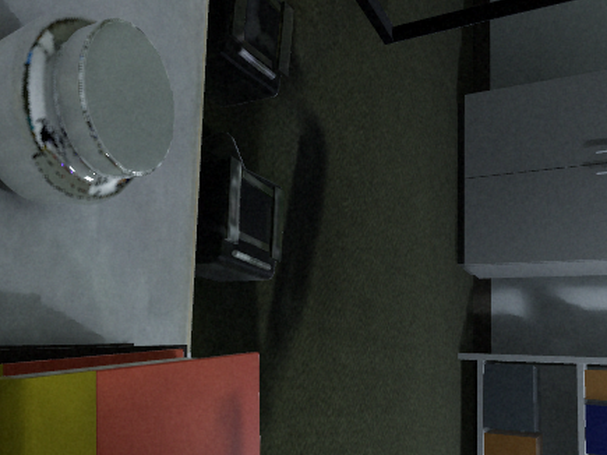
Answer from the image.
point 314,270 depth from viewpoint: 1.827 meters
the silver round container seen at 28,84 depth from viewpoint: 0.238 meters
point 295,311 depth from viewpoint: 1.688 meters
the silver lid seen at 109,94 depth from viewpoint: 0.251 meters
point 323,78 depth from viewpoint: 1.968 meters
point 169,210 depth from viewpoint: 0.393 meters
